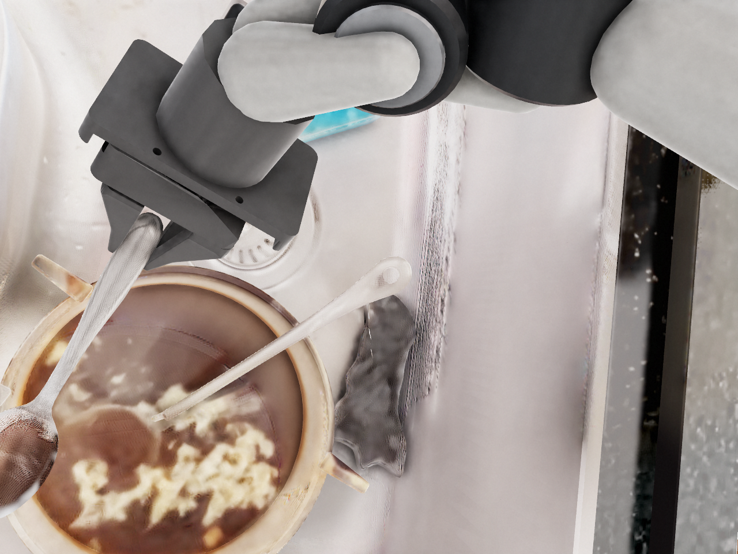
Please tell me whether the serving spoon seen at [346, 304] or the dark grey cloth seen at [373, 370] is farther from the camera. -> the dark grey cloth
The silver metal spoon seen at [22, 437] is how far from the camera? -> 41.3 centimetres
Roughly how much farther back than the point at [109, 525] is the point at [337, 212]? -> 10.2 centimetres
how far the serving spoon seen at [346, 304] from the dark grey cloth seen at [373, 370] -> 11.3 centimetres
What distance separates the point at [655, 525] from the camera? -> 45.0 centimetres
